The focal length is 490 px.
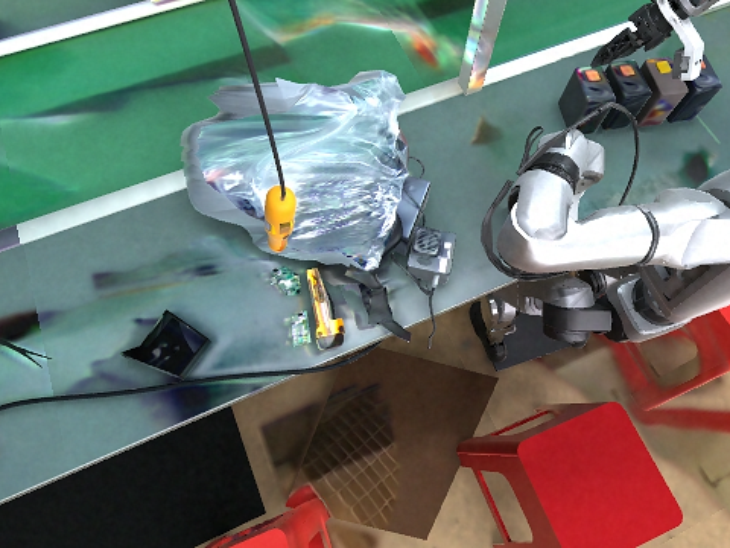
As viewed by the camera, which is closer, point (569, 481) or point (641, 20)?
point (641, 20)

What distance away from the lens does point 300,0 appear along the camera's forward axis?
3.612 ft

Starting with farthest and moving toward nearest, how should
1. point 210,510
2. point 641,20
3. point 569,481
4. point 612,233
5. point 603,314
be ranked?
point 210,510
point 569,481
point 603,314
point 641,20
point 612,233

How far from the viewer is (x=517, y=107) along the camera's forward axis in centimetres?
98.6

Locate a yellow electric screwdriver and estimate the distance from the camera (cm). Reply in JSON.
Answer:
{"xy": [285, 215], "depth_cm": 56.6}

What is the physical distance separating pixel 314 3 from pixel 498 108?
47.9 cm

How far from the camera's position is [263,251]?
86.6 cm

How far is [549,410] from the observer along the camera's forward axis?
51.26 inches

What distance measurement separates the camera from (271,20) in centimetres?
107.8

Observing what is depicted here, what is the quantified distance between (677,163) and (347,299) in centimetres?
69.5

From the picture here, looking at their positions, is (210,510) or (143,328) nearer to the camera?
(143,328)

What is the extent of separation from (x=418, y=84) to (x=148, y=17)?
606mm

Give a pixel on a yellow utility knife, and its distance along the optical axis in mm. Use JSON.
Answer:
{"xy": [324, 318], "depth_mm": 801}

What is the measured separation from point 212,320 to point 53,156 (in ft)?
1.518

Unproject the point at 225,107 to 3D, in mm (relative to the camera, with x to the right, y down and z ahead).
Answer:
(-189, -227, 677)

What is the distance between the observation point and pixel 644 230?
50.3cm

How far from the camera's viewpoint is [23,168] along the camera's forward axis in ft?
3.065

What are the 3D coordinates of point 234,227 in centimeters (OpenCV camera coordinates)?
(-23.1, -8.3, 88.4)

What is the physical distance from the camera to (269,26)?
3.514ft
